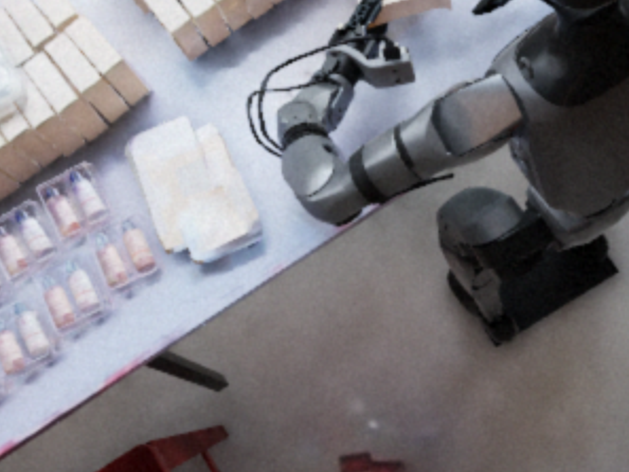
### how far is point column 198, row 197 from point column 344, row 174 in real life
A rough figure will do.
0.3 metres

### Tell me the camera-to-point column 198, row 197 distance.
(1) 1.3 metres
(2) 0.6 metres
1

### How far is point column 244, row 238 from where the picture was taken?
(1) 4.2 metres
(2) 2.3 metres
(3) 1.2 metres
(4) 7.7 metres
3

